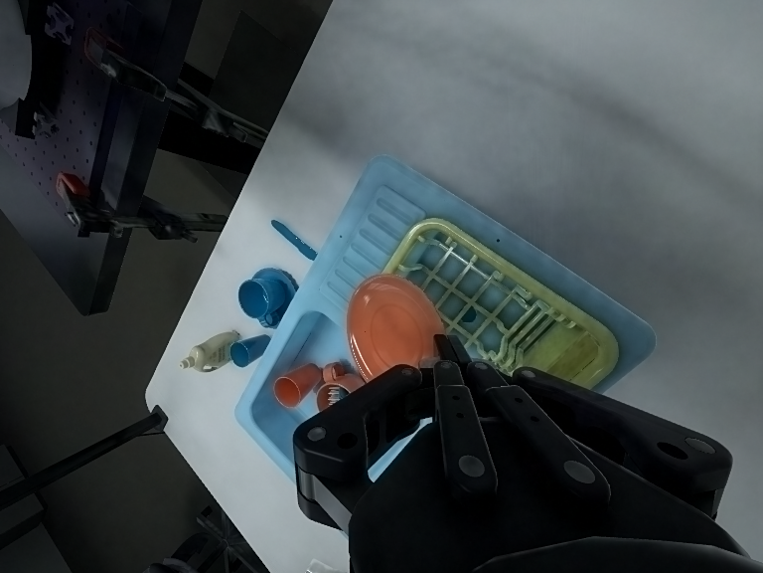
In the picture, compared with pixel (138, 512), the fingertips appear higher.
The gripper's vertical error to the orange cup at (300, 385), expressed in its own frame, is 11.5 cm down.
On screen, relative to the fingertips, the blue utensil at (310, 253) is higher.
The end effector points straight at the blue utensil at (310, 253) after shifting 15.5 cm to the left and 3.7 cm up.
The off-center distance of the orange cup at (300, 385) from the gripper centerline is 14.5 cm to the left.
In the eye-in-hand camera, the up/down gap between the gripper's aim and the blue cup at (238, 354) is 12.3 cm down.
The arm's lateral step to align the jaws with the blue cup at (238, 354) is 27.8 cm to the left.
